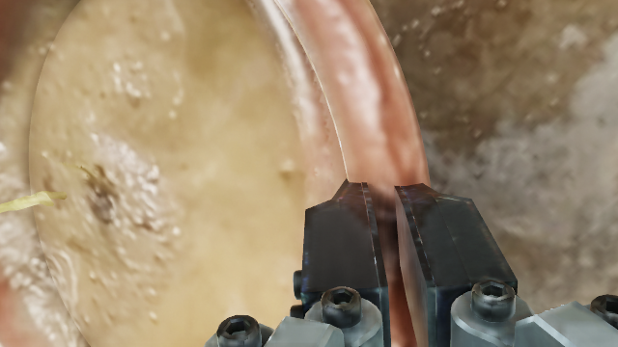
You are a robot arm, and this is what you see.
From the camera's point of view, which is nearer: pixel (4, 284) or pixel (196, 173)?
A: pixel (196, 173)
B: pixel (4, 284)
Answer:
A: pixel (196, 173)
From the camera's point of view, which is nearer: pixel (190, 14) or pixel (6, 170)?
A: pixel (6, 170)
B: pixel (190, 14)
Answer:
B: pixel (190, 14)
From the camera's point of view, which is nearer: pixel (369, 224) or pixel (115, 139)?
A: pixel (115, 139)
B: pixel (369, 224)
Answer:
B: pixel (369, 224)
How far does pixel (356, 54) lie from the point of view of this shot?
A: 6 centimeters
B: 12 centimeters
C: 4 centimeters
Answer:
B: 12 centimeters
